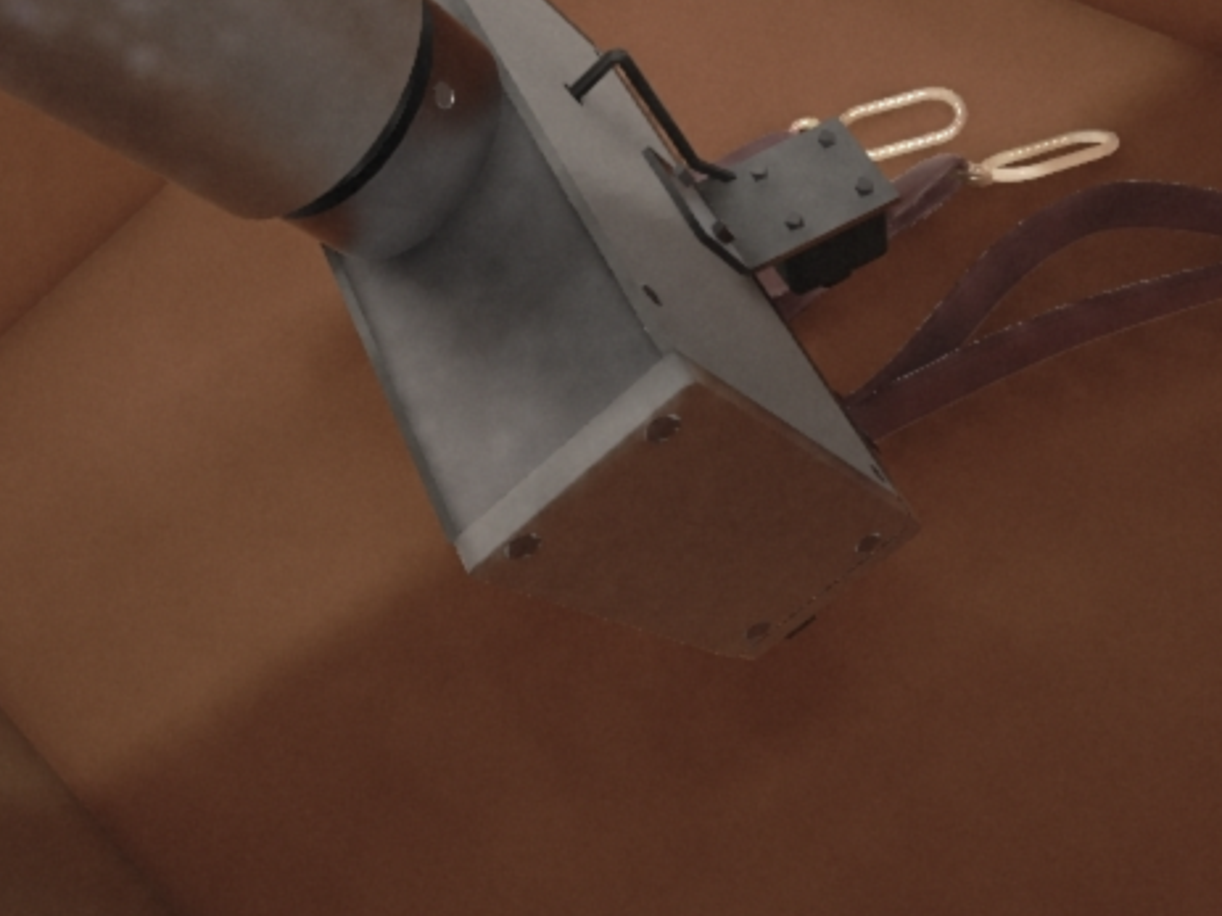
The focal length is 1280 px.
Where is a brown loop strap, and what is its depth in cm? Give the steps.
Location: (1041, 236)
Edge pixels: (1037, 211), (1090, 342)
Apparent size = sqrt((1090 - 1037)^2 + (342 - 211)^2) = 141 px
Physical size: about 3.9 cm
Depth = focal length * physical size / apparent size = 1280 * 3.9 / 141 = 35.4 cm
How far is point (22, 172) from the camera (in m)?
0.443
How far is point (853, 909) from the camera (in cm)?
31.2
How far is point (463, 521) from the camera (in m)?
0.183
